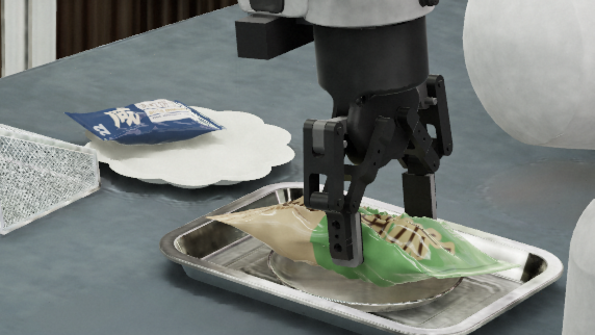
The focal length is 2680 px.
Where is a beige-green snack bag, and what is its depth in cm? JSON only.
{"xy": [385, 261], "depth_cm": 177.4}
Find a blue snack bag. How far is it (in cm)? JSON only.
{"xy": [143, 120], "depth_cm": 204.9}
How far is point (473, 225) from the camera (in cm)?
194.4
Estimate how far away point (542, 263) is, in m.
1.83
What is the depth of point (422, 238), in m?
1.78
